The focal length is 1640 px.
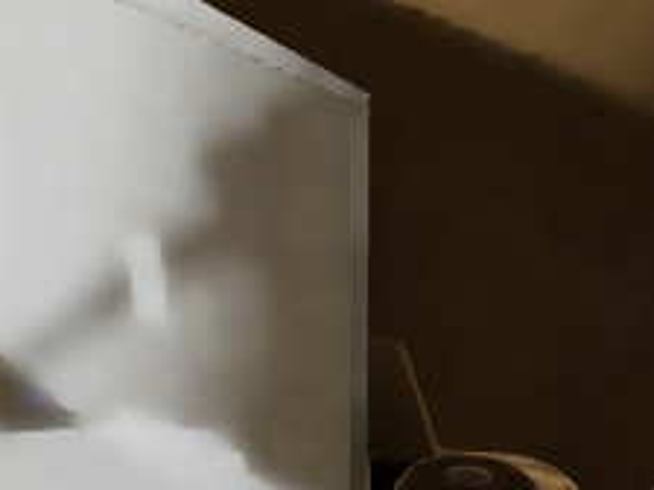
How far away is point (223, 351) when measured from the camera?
14.4cm

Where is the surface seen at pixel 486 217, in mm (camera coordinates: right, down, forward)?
(19, -3, 202)

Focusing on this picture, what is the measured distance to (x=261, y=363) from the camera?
0.139 metres

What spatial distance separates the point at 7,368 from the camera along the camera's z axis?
179 mm

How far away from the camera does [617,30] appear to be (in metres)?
0.182

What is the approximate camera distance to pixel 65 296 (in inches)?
6.45

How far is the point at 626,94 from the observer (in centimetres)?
18.3

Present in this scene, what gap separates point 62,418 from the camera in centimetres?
17.4

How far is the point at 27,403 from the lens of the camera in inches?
7.03

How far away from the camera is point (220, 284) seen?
0.461ft

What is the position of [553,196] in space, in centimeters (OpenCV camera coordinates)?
(2.6, -0.6, 19.3)
